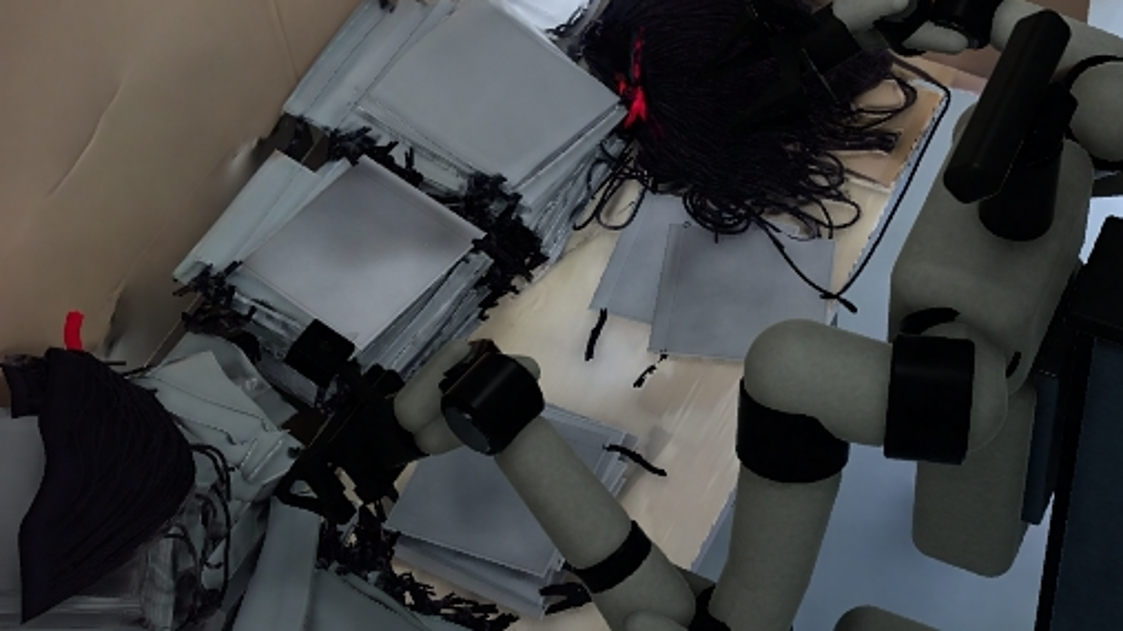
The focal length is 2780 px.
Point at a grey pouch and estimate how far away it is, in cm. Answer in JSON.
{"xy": [729, 302], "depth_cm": 273.2}
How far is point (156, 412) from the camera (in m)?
2.31
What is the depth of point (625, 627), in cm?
218.3
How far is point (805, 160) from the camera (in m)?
2.84
